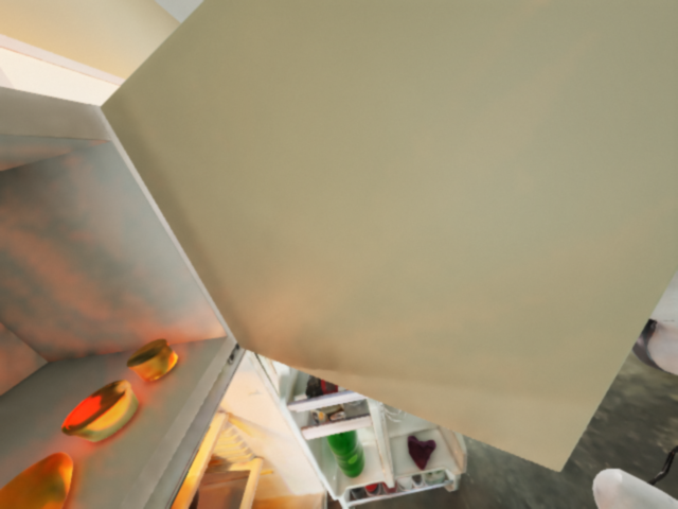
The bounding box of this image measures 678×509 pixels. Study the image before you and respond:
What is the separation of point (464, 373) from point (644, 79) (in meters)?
0.25

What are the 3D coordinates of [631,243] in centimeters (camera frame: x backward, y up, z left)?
(-12.1, 0.7, -17.3)

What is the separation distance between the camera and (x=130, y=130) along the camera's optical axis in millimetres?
288

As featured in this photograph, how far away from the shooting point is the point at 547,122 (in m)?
0.11

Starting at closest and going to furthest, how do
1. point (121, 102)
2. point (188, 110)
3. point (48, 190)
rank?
point (188, 110) < point (121, 102) < point (48, 190)

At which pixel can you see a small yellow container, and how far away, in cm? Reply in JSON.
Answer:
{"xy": [142, 360], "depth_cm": 41.0}

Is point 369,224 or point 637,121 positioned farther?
point 369,224

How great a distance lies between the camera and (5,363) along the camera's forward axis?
1.618 feet

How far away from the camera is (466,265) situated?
0.557ft

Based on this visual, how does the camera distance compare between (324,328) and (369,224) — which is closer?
(369,224)

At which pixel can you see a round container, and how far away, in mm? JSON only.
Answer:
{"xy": [113, 400], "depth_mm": 346}

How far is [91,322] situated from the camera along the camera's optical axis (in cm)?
49.0

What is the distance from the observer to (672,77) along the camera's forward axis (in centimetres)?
9.1

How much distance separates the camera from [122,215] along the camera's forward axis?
0.37 m

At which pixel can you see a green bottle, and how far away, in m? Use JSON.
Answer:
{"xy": [344, 445], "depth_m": 0.645}

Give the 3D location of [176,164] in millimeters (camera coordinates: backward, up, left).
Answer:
(-278, 121, 220)

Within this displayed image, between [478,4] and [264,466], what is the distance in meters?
1.27

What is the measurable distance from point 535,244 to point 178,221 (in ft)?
1.50

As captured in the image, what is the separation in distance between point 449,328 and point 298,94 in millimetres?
251

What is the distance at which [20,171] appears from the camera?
34.3cm
